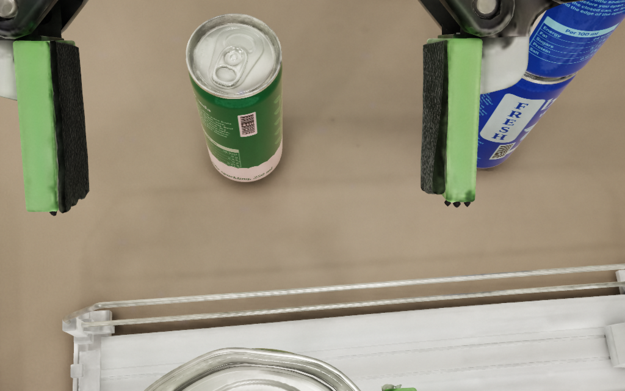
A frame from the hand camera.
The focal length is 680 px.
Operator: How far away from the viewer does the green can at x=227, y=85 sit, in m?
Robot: 0.358 meters
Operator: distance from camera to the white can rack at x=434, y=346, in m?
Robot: 0.437 meters
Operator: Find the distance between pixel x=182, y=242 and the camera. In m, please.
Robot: 0.462 meters
